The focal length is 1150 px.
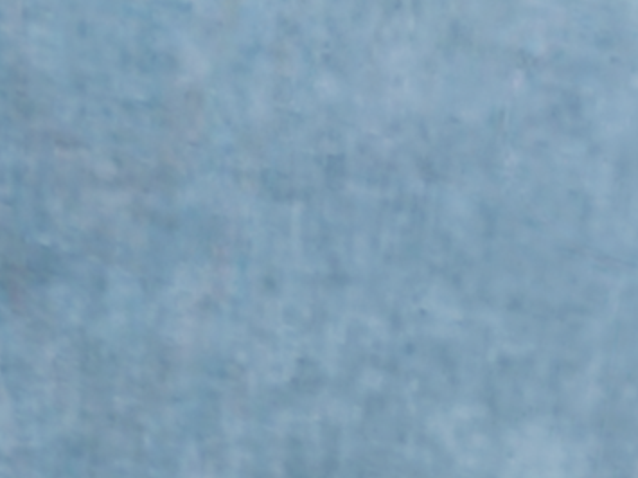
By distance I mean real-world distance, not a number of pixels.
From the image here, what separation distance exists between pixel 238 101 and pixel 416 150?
0.064 m

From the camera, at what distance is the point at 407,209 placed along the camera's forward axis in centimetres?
40.5

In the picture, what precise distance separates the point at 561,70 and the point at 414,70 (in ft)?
0.164

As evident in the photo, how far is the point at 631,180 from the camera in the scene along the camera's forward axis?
0.397 m

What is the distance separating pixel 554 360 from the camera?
0.422m

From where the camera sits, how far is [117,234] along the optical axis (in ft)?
1.354

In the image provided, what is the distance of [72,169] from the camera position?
15.94 inches

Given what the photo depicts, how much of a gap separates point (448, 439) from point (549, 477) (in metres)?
0.042

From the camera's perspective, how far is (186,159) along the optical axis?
15.82 inches

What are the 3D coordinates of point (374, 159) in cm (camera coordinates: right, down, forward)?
(1.9, -2.8, 39.9)

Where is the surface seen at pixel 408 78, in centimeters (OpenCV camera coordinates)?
(3.1, -5.5, 38.8)

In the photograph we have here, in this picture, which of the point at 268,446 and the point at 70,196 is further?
the point at 268,446

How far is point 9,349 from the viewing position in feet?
1.412

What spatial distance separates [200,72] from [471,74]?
0.093 m

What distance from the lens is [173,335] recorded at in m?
0.426

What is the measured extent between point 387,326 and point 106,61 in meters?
0.138

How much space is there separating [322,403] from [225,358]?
40 mm

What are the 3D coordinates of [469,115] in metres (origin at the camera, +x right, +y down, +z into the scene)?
(0.052, -0.042, 0.392)

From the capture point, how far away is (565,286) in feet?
1.352
